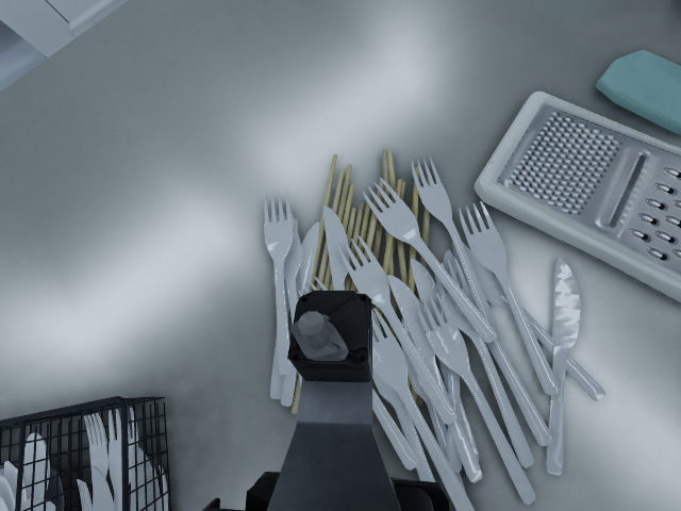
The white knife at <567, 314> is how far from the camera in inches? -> 9.8
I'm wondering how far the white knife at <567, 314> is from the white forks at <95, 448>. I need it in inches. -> 16.1
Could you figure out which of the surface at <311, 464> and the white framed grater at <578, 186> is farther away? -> white framed grater at <578, 186>
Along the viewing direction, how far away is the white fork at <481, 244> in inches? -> 10.7
